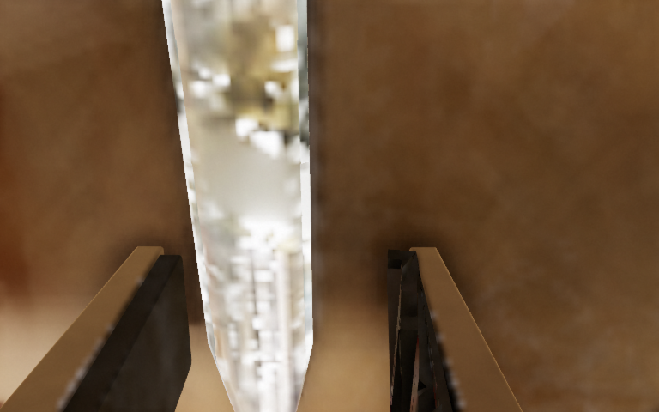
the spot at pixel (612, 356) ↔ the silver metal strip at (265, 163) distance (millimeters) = 71
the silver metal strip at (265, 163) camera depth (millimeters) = 84
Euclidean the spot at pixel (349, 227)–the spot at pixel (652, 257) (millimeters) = 49
